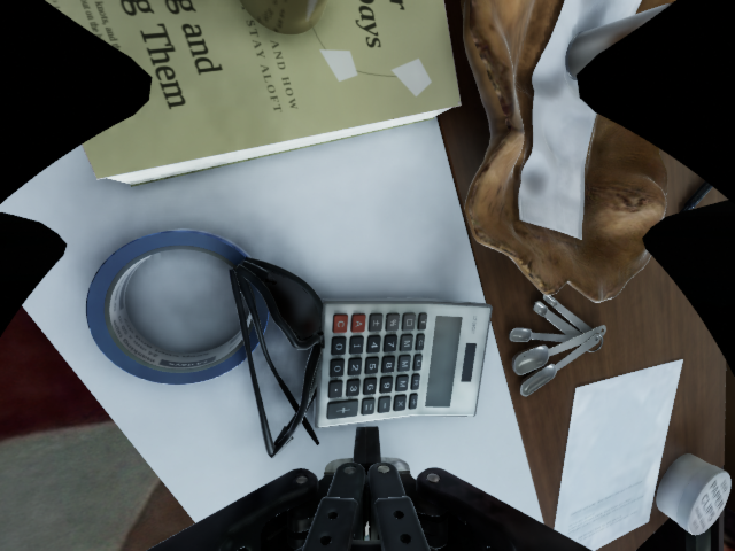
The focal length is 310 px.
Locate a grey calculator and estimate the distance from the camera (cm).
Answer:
(385, 336), 24.8 cm

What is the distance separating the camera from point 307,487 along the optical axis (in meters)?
0.11

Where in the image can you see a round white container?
(687, 464)

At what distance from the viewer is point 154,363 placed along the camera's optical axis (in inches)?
7.34

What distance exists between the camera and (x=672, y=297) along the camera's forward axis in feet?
1.33

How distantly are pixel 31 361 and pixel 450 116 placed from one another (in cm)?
70.7

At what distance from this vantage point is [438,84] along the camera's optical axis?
20.4 centimetres

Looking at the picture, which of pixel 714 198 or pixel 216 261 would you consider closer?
pixel 216 261

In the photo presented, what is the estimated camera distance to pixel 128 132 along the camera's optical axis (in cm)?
14.5

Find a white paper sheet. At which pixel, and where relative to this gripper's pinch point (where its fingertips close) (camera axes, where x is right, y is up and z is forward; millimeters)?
(594, 474), offset (301, -174, 250)

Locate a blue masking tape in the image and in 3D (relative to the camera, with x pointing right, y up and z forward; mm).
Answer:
(121,346), at (-139, -40, 177)

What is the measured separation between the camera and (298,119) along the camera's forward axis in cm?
17.4

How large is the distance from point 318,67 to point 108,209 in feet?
0.48

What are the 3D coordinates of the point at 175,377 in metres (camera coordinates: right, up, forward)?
(-0.117, -0.062, 0.190)

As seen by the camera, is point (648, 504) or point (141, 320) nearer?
point (141, 320)

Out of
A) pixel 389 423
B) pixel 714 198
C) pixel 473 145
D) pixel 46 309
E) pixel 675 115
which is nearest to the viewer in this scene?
pixel 675 115

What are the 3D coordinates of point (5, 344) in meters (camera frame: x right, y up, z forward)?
(-0.564, -0.108, 0.488)

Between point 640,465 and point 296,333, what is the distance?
0.56 m

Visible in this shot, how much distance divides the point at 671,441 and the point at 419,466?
17.67 inches

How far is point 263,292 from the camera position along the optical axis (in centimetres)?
18.3

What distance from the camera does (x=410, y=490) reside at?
4.64 inches
